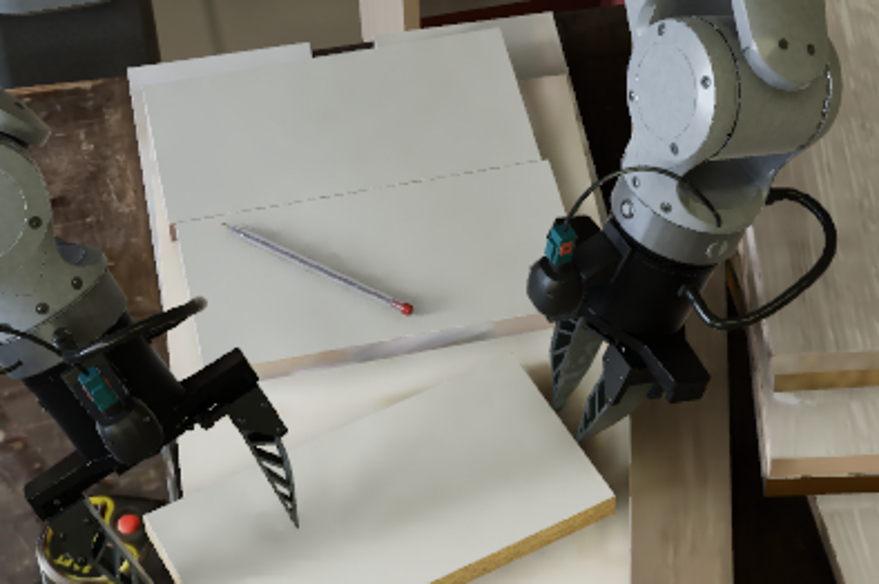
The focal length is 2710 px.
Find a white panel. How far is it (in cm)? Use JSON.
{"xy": [436, 96], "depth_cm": 177.7}
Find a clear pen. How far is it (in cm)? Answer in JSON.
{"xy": [308, 266], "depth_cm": 167.4}
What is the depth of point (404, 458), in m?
1.59
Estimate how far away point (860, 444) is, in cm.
157.1
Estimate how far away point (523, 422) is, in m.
1.60
